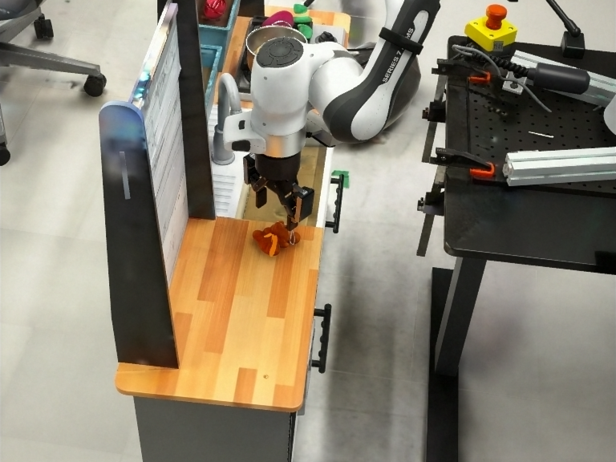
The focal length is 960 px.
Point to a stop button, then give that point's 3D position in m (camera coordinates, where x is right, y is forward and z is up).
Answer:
(496, 34), at (0.363, 1.840, 0.377)

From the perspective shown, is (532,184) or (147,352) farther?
(532,184)

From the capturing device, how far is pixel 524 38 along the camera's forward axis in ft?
10.654

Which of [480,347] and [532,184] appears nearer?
[532,184]

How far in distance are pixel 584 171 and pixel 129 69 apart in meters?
1.798

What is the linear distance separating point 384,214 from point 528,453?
0.787m

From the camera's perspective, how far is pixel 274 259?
1690 mm

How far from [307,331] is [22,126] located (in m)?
1.552

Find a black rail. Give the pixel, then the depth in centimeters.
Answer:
(335,230), 231.4 centimeters

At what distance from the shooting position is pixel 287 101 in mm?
1425

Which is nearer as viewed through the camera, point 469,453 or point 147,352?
point 147,352

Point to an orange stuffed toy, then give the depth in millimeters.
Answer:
[268, 241], 1684 millimeters

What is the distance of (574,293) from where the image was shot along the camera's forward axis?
2.443m

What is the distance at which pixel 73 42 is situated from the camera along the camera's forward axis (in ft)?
10.193

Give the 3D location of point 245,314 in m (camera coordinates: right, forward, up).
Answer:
(-0.105, 1.598, -0.140)

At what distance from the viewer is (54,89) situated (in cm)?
292.8

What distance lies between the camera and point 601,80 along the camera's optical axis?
5.770ft

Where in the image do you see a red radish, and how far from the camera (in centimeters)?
[212,6], 196.1 centimeters

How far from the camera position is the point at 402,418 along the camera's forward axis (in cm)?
215.3

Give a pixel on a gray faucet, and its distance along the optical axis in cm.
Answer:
(223, 106), 177.2 cm

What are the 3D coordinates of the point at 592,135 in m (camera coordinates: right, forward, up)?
(0.507, 1.708, 0.171)

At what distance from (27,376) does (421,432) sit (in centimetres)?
90.2
